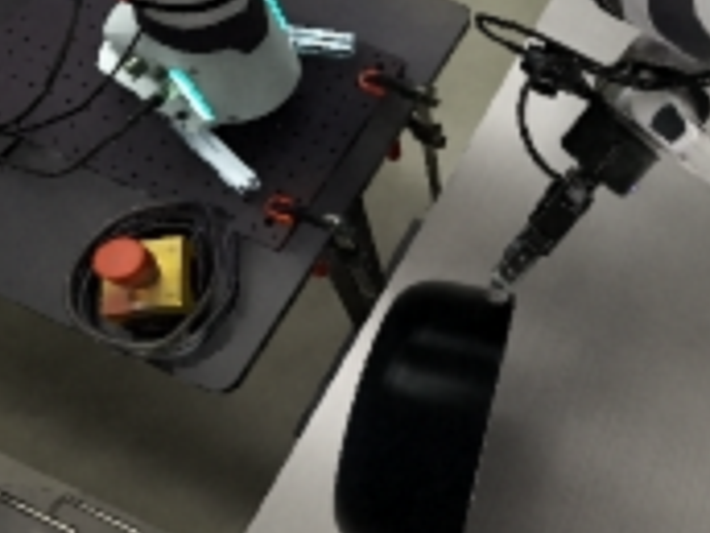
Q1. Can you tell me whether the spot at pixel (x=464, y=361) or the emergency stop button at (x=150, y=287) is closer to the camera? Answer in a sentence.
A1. The spot at pixel (x=464, y=361) is closest.

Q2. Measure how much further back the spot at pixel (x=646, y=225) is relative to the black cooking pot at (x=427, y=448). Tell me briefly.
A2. Roughly 286 mm.

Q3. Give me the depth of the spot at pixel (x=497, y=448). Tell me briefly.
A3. Close to 702 mm.

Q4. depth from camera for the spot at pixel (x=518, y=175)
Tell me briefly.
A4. Estimated at 820 mm.

